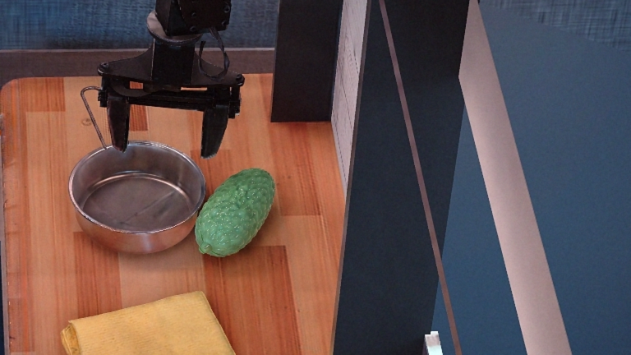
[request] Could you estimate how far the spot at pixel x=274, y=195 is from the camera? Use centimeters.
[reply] Roughly 174 centimetres
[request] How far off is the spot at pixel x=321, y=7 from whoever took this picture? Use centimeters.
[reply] Roughly 173 centimetres
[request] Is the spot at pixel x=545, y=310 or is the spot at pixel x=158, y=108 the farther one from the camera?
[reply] The spot at pixel x=158, y=108
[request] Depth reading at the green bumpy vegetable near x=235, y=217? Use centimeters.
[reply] Roughly 167 centimetres
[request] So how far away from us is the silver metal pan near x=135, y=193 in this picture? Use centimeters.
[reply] Roughly 173 centimetres
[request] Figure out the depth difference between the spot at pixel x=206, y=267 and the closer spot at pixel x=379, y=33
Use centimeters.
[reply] Roughly 36 centimetres
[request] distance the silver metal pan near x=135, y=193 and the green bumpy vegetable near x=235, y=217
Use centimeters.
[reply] Roughly 10 centimetres
